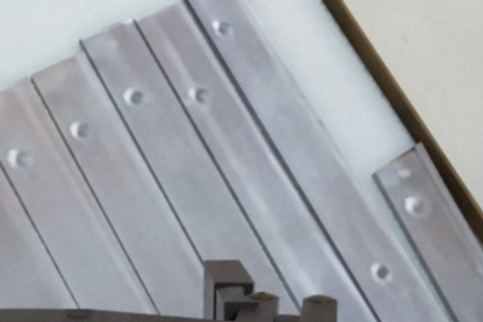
Question: Could you work out how far sideways the hand has to go to line up with the spot at pixel (473, 260)?
Options: 18.3 centimetres left | 18.3 centimetres right
Answer: 18.3 centimetres right

Question: Robot self-check: advance 20 centimetres in gripper direction; still short of the spot at pixel (473, 260)?
Options: No | Yes
Answer: Yes

Question: How far does the spot at pixel (76, 170) lie from the point of view of this shot?
Options: 85.9 centimetres | 181.7 centimetres | 40.7 centimetres
Answer: 40.7 centimetres

Question: Are the gripper fingertips closer than 50 centimetres to the spot at pixel (280, 64)?
Options: No | Yes
Answer: Yes

Question: by how far is the spot at pixel (76, 170) above or below the gripper axis in the wrist cam image
Report lengths in cm.
Answer: 0.2 centimetres up

